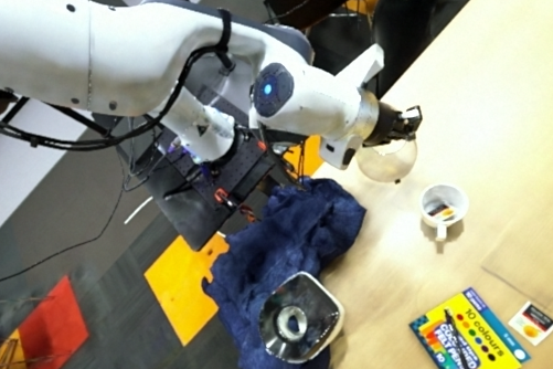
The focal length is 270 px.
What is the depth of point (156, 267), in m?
1.908
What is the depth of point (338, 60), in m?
1.892
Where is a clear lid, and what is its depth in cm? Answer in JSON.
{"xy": [375, 161], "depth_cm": 56.5}
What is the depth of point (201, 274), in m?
1.757
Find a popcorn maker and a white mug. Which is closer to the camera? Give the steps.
Popcorn maker: at (278, 337), depth ≈ 52.8 cm
White mug: at (443, 191), depth ≈ 64.0 cm
Comparison: 52.8 < 64.0
Closer to the camera: popcorn maker
